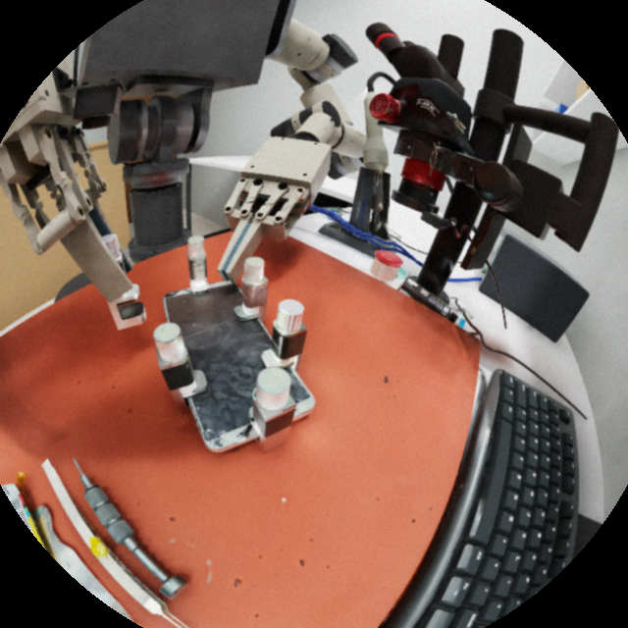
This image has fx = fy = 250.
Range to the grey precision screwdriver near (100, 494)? 0.073 m
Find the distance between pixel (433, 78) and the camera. 0.157 m
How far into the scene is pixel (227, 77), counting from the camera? 0.235 m
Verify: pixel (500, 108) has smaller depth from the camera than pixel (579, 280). Yes
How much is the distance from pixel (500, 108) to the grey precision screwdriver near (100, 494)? 0.484 m
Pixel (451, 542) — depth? 0.090 m
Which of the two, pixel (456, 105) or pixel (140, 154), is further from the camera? Pixel (140, 154)
